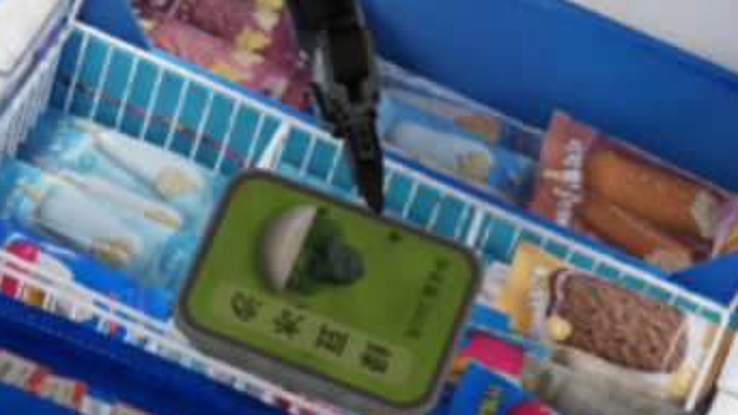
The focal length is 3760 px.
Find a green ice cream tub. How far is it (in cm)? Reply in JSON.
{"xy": [386, 355], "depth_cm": 244.5}
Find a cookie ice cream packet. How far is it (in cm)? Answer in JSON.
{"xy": [609, 321], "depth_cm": 292.3}
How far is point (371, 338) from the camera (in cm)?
244.9
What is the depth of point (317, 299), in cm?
245.7
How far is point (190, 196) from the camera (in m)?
2.996
